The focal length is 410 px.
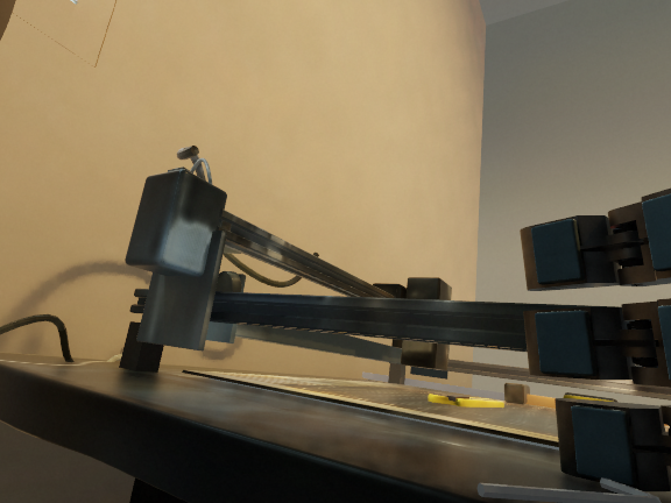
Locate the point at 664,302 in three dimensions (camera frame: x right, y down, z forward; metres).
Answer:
(0.099, 0.015, 0.129)

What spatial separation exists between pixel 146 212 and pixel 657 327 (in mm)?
278

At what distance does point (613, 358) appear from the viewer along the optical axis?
0.143m

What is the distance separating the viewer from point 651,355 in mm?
137

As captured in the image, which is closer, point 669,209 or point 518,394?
point 669,209

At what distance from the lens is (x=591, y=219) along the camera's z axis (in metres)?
0.150

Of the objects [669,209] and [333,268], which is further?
[333,268]

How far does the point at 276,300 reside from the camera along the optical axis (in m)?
0.256

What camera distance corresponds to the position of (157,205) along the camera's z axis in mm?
273

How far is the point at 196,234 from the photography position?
0.278 meters

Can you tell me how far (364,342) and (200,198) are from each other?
373 mm

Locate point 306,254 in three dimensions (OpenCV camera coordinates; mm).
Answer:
(-28, 3, 385)

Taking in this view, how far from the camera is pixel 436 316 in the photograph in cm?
20.9

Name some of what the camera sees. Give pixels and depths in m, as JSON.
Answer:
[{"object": "thick curved cord", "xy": [260, 277], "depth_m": 0.468}, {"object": "hammer", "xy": [517, 396], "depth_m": 0.532}, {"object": "brown woven mat", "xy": [332, 398], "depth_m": 0.257}, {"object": "yellow utility knife", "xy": [472, 402], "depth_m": 0.359}]

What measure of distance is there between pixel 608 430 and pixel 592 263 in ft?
0.179

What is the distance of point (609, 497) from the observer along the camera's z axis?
0.112 meters

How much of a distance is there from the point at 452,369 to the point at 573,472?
0.595 m
